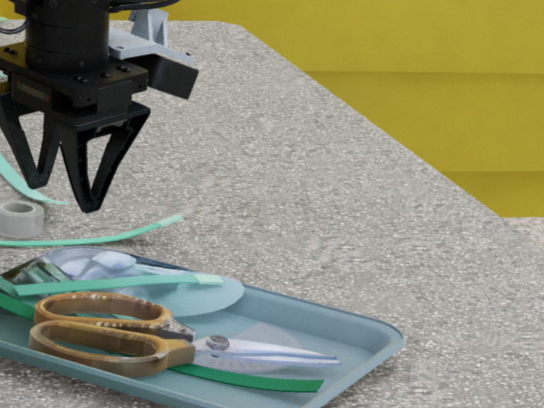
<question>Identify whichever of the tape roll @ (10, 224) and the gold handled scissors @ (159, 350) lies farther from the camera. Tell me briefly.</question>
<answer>The tape roll lies farther out.</answer>
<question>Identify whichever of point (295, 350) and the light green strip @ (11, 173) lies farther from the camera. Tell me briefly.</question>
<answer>The light green strip @ (11, 173) lies farther out.</answer>
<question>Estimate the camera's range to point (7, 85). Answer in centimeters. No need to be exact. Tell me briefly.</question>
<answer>Its depth is about 145 cm.</answer>
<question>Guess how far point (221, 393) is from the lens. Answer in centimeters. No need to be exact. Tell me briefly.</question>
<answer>The camera is 135 cm from point (221, 393).</answer>
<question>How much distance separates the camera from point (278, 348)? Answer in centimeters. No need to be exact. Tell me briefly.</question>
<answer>Depth: 140 cm.</answer>
